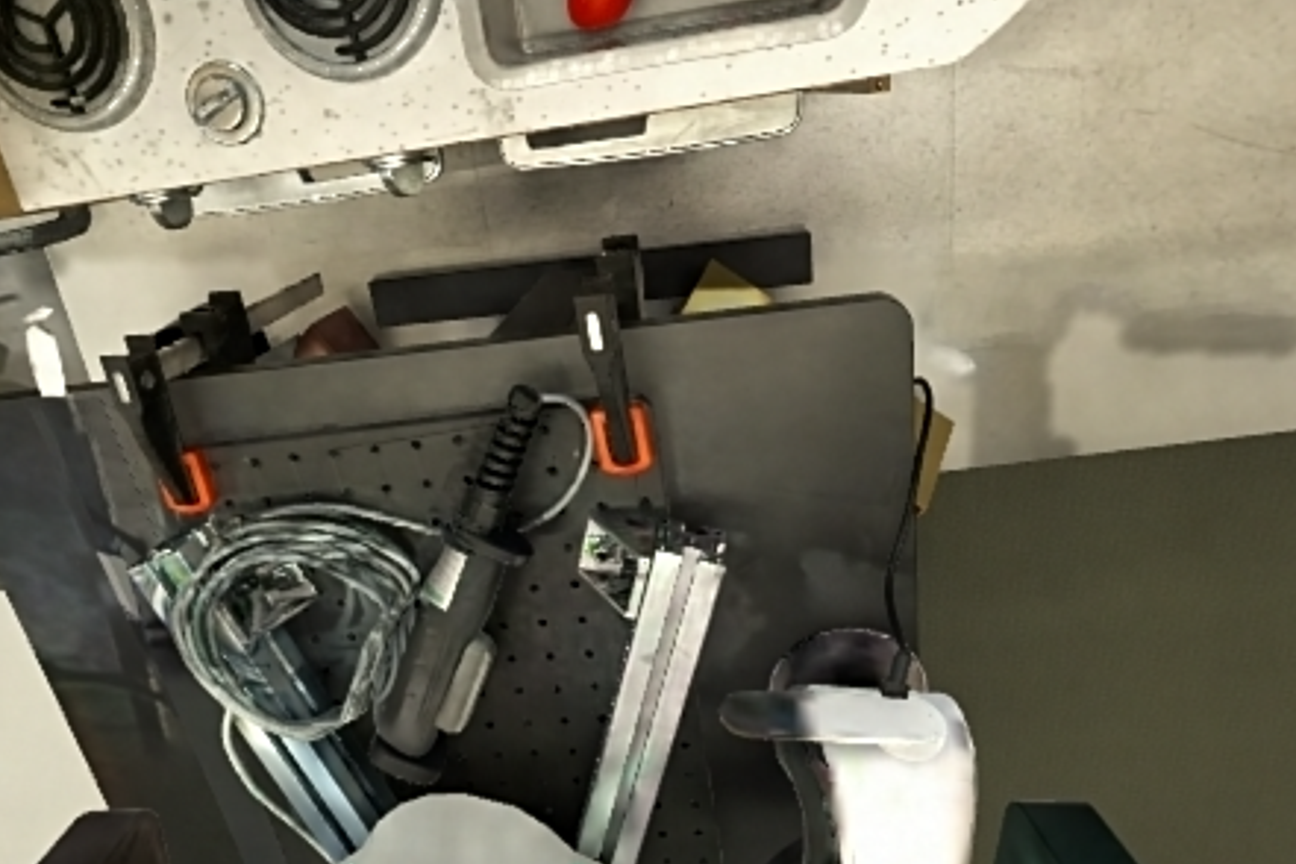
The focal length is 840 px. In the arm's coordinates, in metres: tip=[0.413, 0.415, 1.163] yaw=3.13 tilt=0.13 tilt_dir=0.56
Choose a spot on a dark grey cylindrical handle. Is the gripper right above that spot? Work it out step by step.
Dark grey cylindrical handle: pixel (418, 668)
Spot straight below the gripper: (707, 166)
Error right in the picture ≈ -0.147 m
Error up in the picture ≈ -0.231 m
Picture right, in the arm's axes = (cos(yaw), sin(yaw)) = (cos(3.13), sin(3.13)) = (-1.000, 0.012)
Picture up, in the arm's axes = (-sin(yaw), cos(yaw)) = (-0.012, -1.000)
Move = error right × picture right + error up × picture up = -0.147 × (-1.000, 0.012) + (-0.231) × (-0.012, -1.000) = (0.150, 0.229) m
Target = tip + move = (0.413, 0.415) + (0.150, 0.229) = (0.563, 0.644) m
Distance to move = √(0.150² + 0.229²) = 0.274 m
Lined up (within 0.02 m)? 0.274 ≥ 0.02, so no
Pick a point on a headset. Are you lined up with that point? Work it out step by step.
Headset: pixel (856, 750)
Spot straight below the gripper: (707, 166)
Error right in the picture ≈ 0.087 m
Error up in the picture ≈ -0.195 m
Picture right, in the arm's axes = (cos(yaw), sin(yaw)) = (cos(3.13), sin(3.13)) = (-1.000, 0.012)
Picture up, in the arm's axes = (-sin(yaw), cos(yaw)) = (-0.012, -1.000)
Move = error right × picture right + error up × picture up = 0.087 × (-1.000, 0.012) + (-0.195) × (-0.012, -1.000) = (-0.085, 0.196) m
Target = tip + move = (0.413, 0.415) + (-0.085, 0.196) = (0.328, 0.611) m
Distance to move = √((-0.085)² + 0.196²) = 0.214 m
Lined up (within 0.02 m)? 0.214 ≥ 0.02, so no
